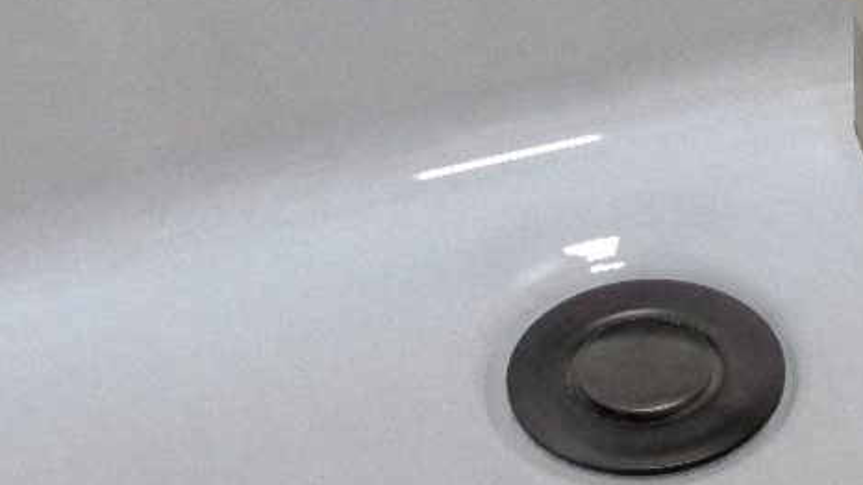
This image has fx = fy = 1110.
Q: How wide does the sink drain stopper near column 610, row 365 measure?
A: 3.1 cm
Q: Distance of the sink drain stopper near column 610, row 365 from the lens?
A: 24.9 cm
